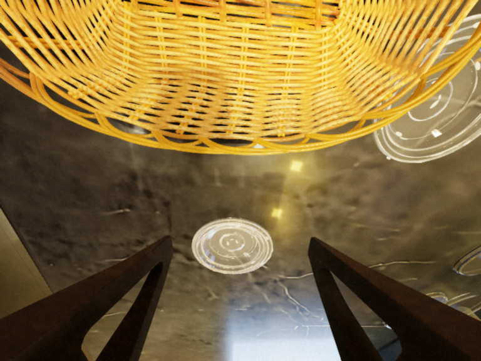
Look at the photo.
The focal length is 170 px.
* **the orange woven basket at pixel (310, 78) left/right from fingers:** right 2 inches
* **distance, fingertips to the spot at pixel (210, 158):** 3 inches
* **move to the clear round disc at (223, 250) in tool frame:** left 1 inch, down 3 inches, forward 3 inches
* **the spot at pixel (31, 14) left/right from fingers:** left 4 inches
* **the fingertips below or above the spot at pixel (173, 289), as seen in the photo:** above
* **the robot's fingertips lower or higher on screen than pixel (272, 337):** higher
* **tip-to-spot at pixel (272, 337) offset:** right 3 inches, down 14 inches, forward 4 inches
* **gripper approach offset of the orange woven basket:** 2 inches
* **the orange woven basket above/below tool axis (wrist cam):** up 4 inches
